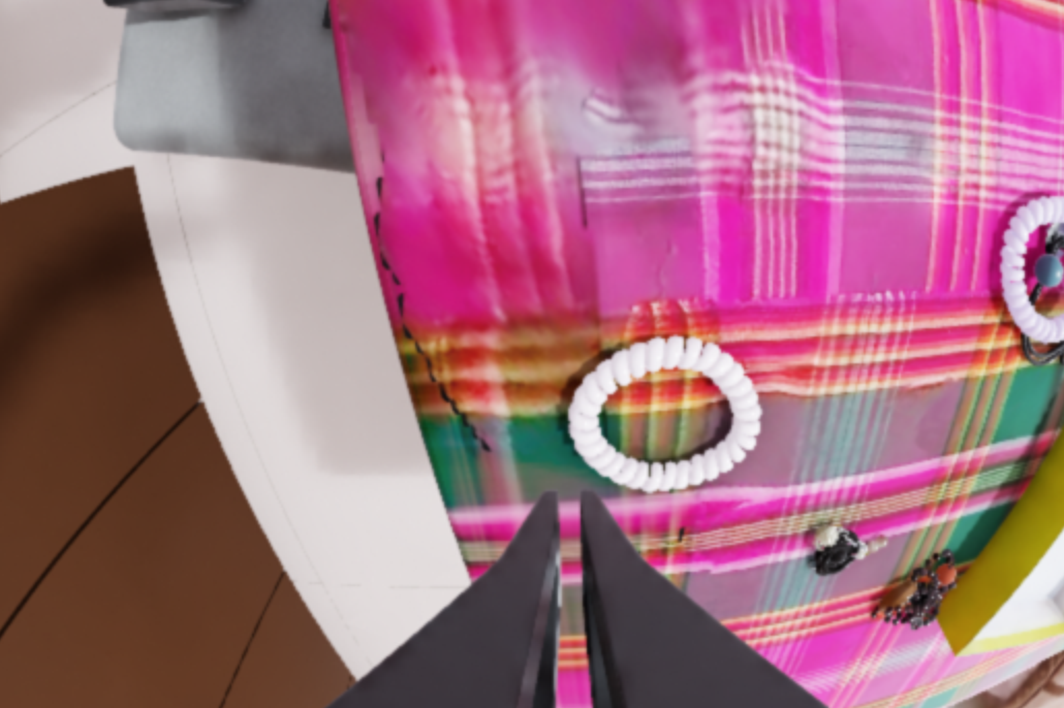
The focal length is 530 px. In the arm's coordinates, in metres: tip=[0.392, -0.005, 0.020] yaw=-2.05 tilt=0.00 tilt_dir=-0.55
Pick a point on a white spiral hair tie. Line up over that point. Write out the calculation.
White spiral hair tie: at (732, 378)
Spot straight below the gripper: (567, 396)
Error right in the picture ≈ 0.047 m
Error up in the picture ≈ 0.009 m
Picture right, in the arm's axes = (cos(yaw), sin(yaw)) = (cos(-2.05), sin(-2.05)) = (-0.461, -0.887)
Picture up, in the arm's axes = (-sin(yaw), cos(yaw)) = (0.887, -0.461)
Move = error right × picture right + error up × picture up = 0.047 × (-0.461, -0.887) + 0.009 × (0.887, -0.461) = (-0.014, -0.046) m
New position = tip + move = (0.392, -0.005) + (-0.014, -0.046) = (0.378, -0.051) m
Distance to move = √((-0.014)² + (-0.046)²) = 0.048 m
Lined up to begin with (within 0.02 m)? 0.048 ≥ 0.02, so no
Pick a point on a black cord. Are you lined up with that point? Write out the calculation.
Black cord: at (1052, 267)
Spot straight below the gripper: (567, 396)
Error right in the picture ≈ 0.171 m
Error up in the picture ≈ 0.049 m
Picture right, in the arm's axes = (cos(yaw), sin(yaw)) = (cos(-2.05), sin(-2.05)) = (-0.461, -0.887)
Picture up, in the arm's axes = (-sin(yaw), cos(yaw)) = (0.887, -0.461)
Move = error right × picture right + error up × picture up = 0.171 × (-0.461, -0.887) + 0.049 × (0.887, -0.461) = (-0.035, -0.174) m
New position = tip + move = (0.392, -0.005) + (-0.035, -0.174) = (0.357, -0.179) m
Distance to move = √((-0.035)² + (-0.174)²) = 0.177 m
Lined up (within 0.02 m)? 0.177 ≥ 0.02, so no
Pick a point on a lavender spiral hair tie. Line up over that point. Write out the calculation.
Lavender spiral hair tie: at (1054, 211)
Spot straight below the gripper: (567, 396)
Error right in the picture ≈ 0.167 m
Error up in the picture ≈ 0.069 m
Picture right, in the arm's axes = (cos(yaw), sin(yaw)) = (cos(-2.05), sin(-2.05)) = (-0.461, -0.887)
Picture up, in the arm's axes = (-sin(yaw), cos(yaw)) = (0.887, -0.461)
Move = error right × picture right + error up × picture up = 0.167 × (-0.461, -0.887) + 0.069 × (0.887, -0.461) = (-0.016, -0.180) m
New position = tip + move = (0.392, -0.005) + (-0.016, -0.180) = (0.376, -0.185) m
Distance to move = √((-0.016)² + (-0.180)²) = 0.181 m
Lined up to begin with (within 0.02 m)? 0.181 ≥ 0.02, so no
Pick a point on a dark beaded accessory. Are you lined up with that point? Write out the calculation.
Dark beaded accessory: at (924, 601)
Spot straight below the gripper: (567, 396)
Error right in the picture ≈ 0.172 m
Error up in the picture ≈ -0.117 m
Picture right, in the arm's axes = (cos(yaw), sin(yaw)) = (cos(-2.05), sin(-2.05)) = (-0.461, -0.887)
Picture up, in the arm's axes = (-sin(yaw), cos(yaw)) = (0.887, -0.461)
Move = error right × picture right + error up × picture up = 0.172 × (-0.461, -0.887) + (-0.117) × (0.887, -0.461) = (-0.183, -0.099) m
New position = tip + move = (0.392, -0.005) + (-0.183, -0.099) = (0.209, -0.104) m
Distance to move = √((-0.183)² + (-0.099)²) = 0.208 m
Lined up (within 0.02 m)? 0.208 ≥ 0.02, so no
